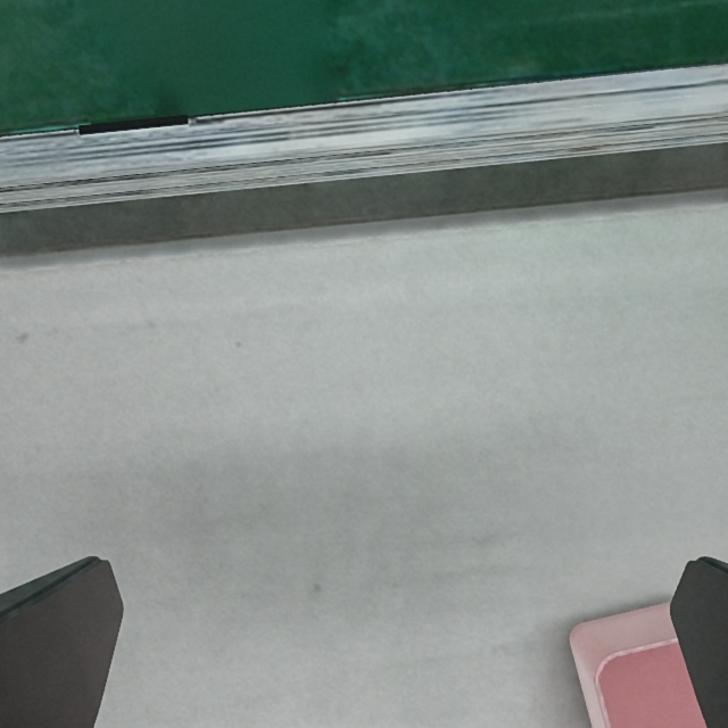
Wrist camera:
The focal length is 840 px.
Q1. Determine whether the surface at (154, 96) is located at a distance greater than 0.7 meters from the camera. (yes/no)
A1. no

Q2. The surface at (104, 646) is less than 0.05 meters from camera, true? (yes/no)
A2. no

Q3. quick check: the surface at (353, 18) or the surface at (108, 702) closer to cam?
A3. the surface at (353, 18)

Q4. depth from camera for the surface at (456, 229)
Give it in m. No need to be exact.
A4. 0.54 meters

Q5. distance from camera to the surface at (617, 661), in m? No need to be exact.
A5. 0.50 meters

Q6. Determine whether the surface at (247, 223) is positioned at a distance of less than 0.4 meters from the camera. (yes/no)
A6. no

